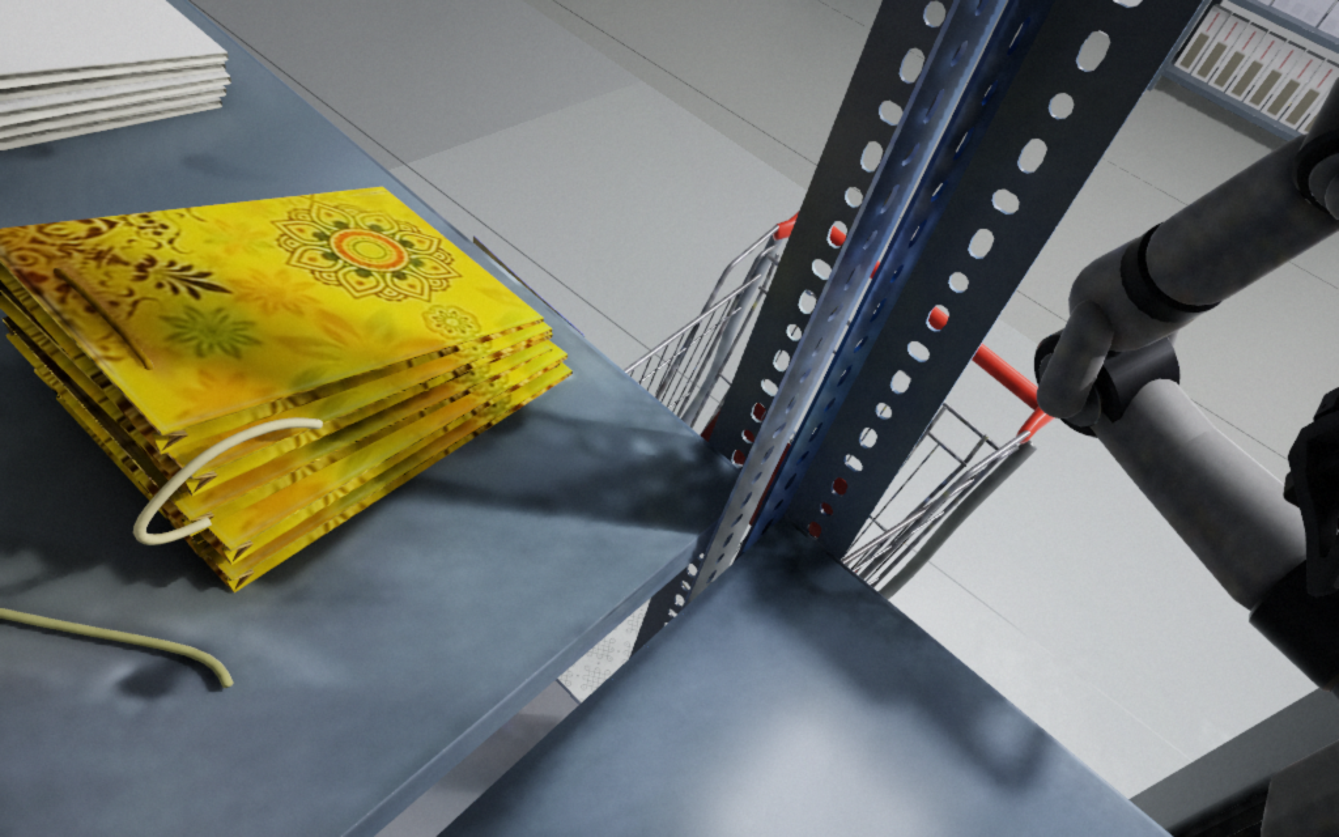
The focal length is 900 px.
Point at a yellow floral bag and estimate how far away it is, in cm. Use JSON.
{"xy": [199, 340], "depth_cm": 37.5}
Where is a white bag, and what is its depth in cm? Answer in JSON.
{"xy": [16, 110], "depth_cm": 50.7}
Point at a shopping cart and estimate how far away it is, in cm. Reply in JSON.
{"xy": [994, 361], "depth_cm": 114.5}
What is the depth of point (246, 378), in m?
0.369
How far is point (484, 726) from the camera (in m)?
0.378
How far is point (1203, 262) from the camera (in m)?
0.526
